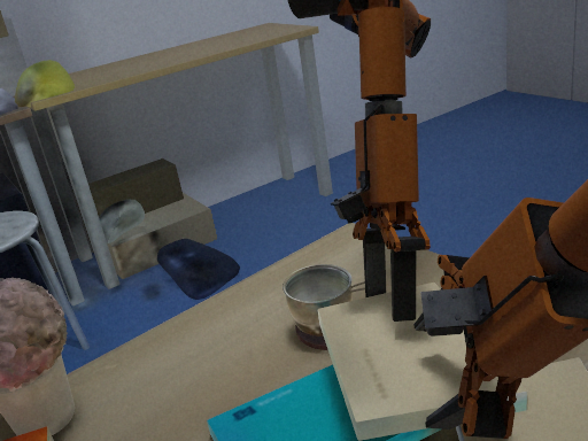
How far is the white stool at (x=17, y=224) located from pixel (x=403, y=401)?
A: 171 centimeters B: 333 centimeters C: 651 centimeters
A: 171 centimeters
What's nearer the camera in this picture, pixel (x=488, y=241) or the white stool at (x=17, y=224)?
A: pixel (x=488, y=241) B: the white stool at (x=17, y=224)
A: pixel (x=488, y=241)
Using depth, how far is pixel (x=25, y=215) from pixel (x=474, y=335)?
A: 185 centimeters B: 317 centimeters C: 108 centimeters
A: 185 centimeters
